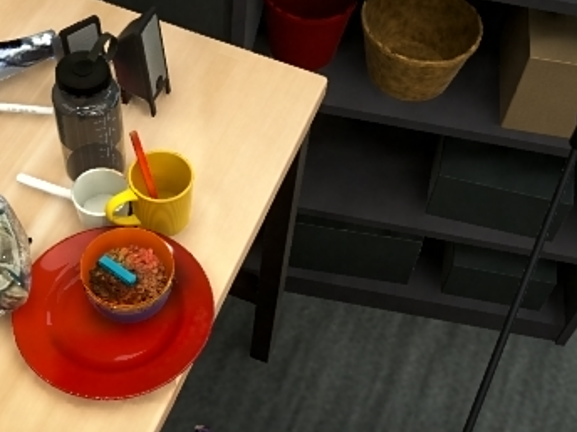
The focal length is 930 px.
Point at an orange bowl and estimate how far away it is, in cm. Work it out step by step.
Location: (160, 248)
Opposite edges: (80, 267), (174, 267)
Span in pixels = 174 - 80 = 94 px
Actual span: about 12.2 cm
Distance from the camera = focal length * actual span / span in pixels = 930 * 12.2 / 94 = 120.7 cm
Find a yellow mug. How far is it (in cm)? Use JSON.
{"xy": [171, 166], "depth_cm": 130.9}
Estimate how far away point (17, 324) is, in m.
1.20
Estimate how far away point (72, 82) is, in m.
1.20
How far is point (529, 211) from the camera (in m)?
2.06
